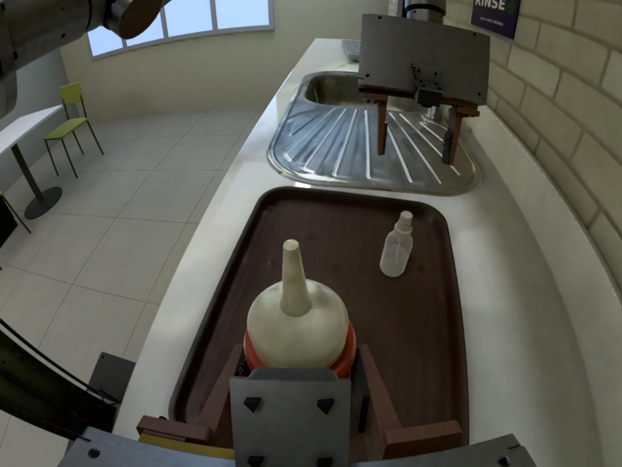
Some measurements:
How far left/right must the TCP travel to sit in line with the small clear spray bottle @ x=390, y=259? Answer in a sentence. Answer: Lining my fingers up with the small clear spray bottle @ x=390, y=259 takes a sideways move of 4.1 inches right.
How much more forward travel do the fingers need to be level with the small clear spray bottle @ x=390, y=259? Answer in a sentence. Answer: In the gripper's forward direction, the gap from the tips to the small clear spray bottle @ x=390, y=259 measures 9.0 inches.
